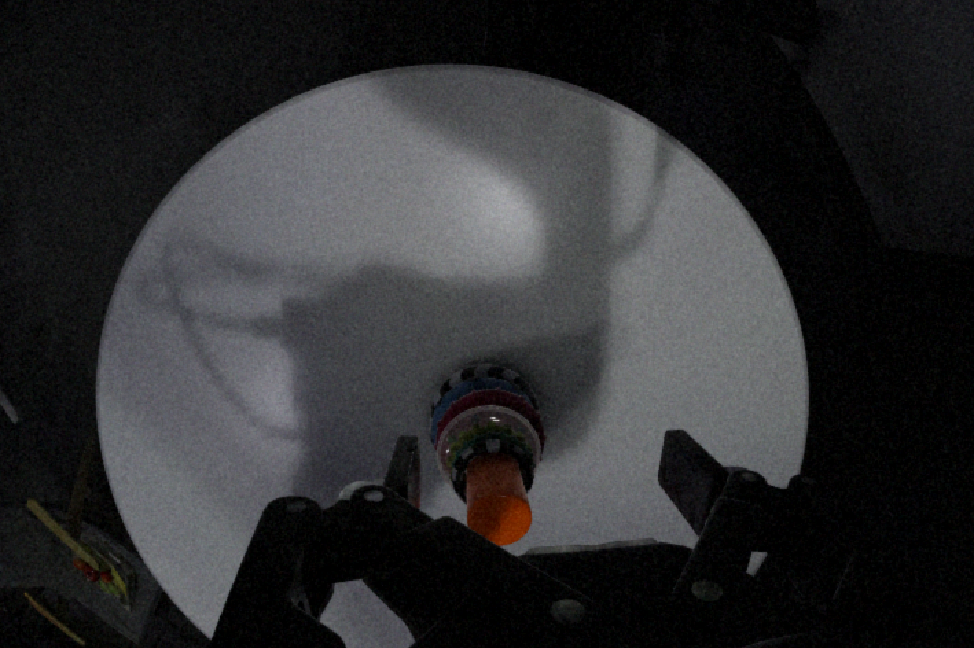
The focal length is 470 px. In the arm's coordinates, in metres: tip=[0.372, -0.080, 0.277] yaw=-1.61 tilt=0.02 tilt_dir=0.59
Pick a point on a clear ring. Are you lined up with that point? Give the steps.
Clear ring: pixel (484, 418)
Where the gripper would land: (490, 319)
Offset right in the picture ~ -0.010 m
Offset up in the picture ~ -0.058 m
Picture right, in the arm's axes = (cos(yaw), sin(yaw)) = (cos(-1.61), sin(-1.61)) = (-0.039, -0.999)
Picture up, in the arm's axes = (-sin(yaw), cos(yaw)) = (0.999, -0.039)
Move = offset right * picture right + offset up * picture up = -0.010 * (-0.039, -0.999) + (-0.058) * (0.999, -0.039) = (-0.058, 0.012) m
Goal = tip + move = (0.372, -0.080) + (-0.058, 0.012) = (0.314, -0.068) m
Length of the move = sqrt((-0.058)**2 + 0.012**2) = 0.059 m
Lined up (within 0.02 m)? 0.059 >= 0.02, so no
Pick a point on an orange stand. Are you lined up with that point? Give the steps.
Orange stand: pixel (500, 492)
Where the gripper would land: (490, 319)
Offset right in the picture ~ -0.004 m
Offset up in the picture ~ -0.073 m
Picture right, in the arm's axes = (cos(yaw), sin(yaw)) = (cos(-1.61), sin(-1.61)) = (-0.039, -0.999)
Picture up, in the arm's axes = (-sin(yaw), cos(yaw)) = (0.999, -0.039)
Move = offset right * picture right + offset up * picture up = -0.004 * (-0.039, -0.999) + (-0.073) * (0.999, -0.039) = (-0.073, 0.007) m
Goal = tip + move = (0.372, -0.080) + (-0.073, 0.007) = (0.299, -0.073) m
Length of the move = sqrt((-0.073)**2 + 0.007**2) = 0.073 m
Lined up (within 0.02 m)? 0.073 >= 0.02, so no
